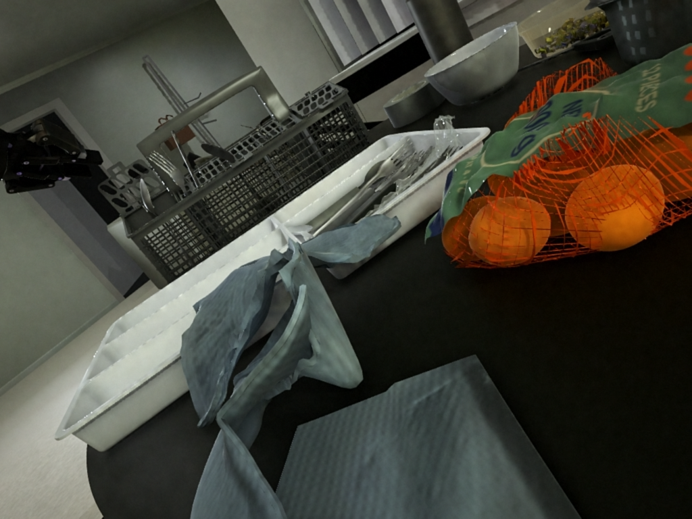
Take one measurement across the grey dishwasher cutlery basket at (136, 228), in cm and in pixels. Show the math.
True span ≈ 47.3 cm
Edge pixels: (125, 232), (340, 86)
Span in pixels = √((340 - 125)² + (232 - 86)²) = 260 px
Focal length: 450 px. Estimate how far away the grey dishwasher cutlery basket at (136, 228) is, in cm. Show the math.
Depth = focal length · true span / span in pixels = 450 · 47.3 / 260 = 81.9 cm
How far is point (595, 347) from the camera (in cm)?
22.5
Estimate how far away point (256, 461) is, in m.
0.295
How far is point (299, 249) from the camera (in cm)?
27.2
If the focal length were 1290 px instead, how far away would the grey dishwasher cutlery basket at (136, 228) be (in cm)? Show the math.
Depth = focal length · true span / span in pixels = 1290 · 47.3 / 260 = 234.7 cm
